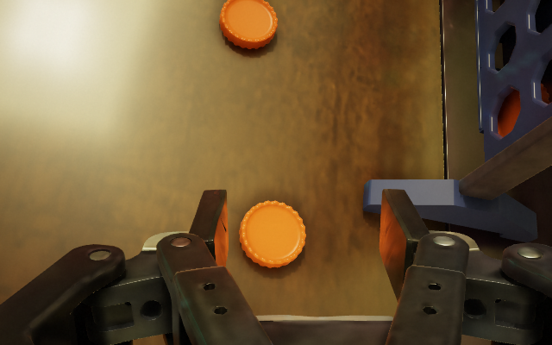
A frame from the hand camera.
Sideways and up-down adjustment to point the claw at the orange disc near x=268, y=241? (Unit: inches) Answer: 0.5 inches to the left; 1.9 inches down
Which way is pixel x=379, y=194 from the fingertips, left or right, and how far? (Unit: inches) Answer: 1.7 inches to the right
How far left or right should I steer the arm to line up with pixel x=372, y=122? (Unit: inches) Answer: 1.7 inches to the right
How far ahead of the fingertips is pixel x=372, y=122, measured along the gripper's pointing direction? (Unit: inches) Answer: ~5.6 inches
How far in front of the tool tip does the orange disc near x=268, y=241 sit along the gripper's pointing direction, ignoring sideways offset? (Unit: inches) Answer: ~3.1 inches
how far forward must the claw go to be level with pixel x=379, y=194
(Unit: inches) Answer: ~4.0 inches
